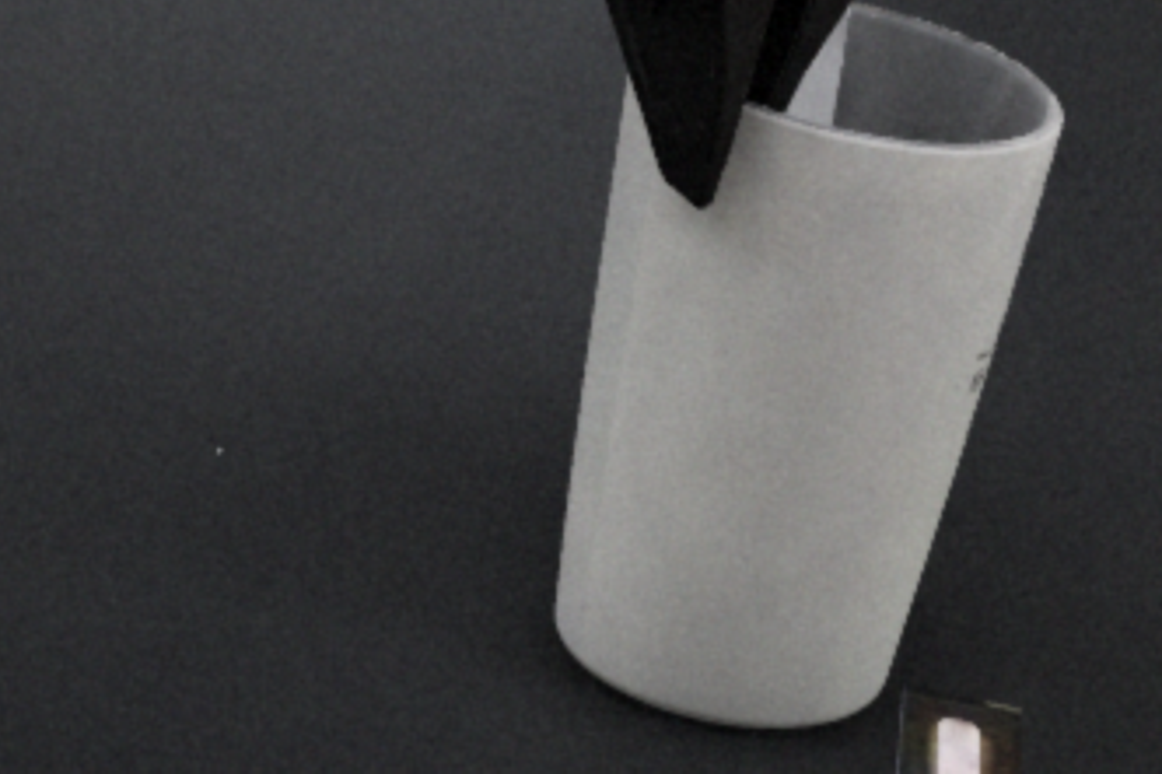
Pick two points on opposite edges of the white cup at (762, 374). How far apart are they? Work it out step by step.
True size ~ 14.8 cm
Edges: (662, 710), (872, 7)
Size in pixels = sqrt((872 - 662)**2 + (710 - 7)**2) = 734 px
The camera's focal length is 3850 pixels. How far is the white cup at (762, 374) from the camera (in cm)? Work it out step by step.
Distance = focal length * true size / size in pixels = 3850 * 14.8 / 734 = 77.6 cm
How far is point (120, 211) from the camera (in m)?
0.928
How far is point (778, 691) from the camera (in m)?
0.755
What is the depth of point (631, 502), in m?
0.746
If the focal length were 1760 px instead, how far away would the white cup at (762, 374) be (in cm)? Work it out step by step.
Distance = focal length * true size / size in pixels = 1760 * 14.8 / 734 = 35.5 cm
